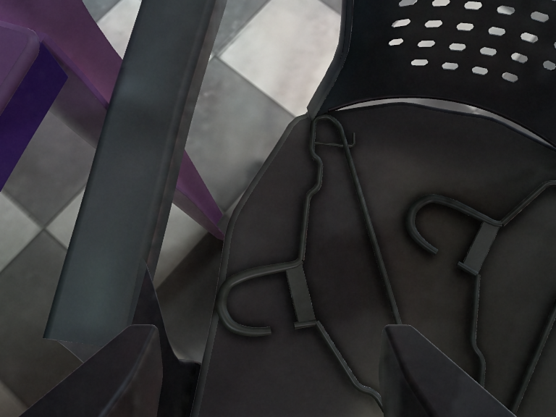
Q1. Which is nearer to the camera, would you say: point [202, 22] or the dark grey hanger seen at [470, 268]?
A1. point [202, 22]

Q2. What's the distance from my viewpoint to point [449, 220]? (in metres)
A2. about 0.566 m

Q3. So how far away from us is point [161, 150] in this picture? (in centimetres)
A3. about 35.0 cm

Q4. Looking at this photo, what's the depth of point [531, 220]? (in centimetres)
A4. about 56.3 cm

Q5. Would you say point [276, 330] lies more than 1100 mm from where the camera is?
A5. no

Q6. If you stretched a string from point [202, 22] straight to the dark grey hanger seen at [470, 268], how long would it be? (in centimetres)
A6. about 34.2 cm

